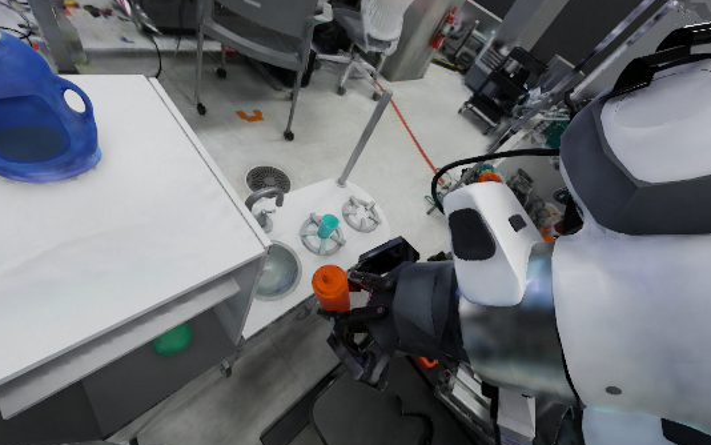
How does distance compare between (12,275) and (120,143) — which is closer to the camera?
(12,275)

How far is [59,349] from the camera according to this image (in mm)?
172

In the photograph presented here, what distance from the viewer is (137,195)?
0.250 meters

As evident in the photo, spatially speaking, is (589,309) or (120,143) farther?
(120,143)

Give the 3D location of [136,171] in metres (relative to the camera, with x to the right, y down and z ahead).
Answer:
(-0.226, -0.053, 0.263)

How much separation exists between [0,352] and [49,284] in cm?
4.5

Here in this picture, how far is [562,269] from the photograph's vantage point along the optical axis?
133mm

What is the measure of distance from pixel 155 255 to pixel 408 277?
0.218 m

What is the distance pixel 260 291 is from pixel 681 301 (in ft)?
2.276

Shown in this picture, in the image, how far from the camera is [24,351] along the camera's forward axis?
0.541 feet

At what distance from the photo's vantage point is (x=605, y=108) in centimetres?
14.4

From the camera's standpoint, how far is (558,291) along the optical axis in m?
0.128

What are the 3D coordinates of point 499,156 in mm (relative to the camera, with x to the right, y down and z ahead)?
(110, -51, 209)

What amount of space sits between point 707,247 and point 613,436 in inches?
17.08

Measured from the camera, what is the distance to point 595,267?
127 mm

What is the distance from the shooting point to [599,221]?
0.131 m

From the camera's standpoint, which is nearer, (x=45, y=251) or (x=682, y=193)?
(x=682, y=193)
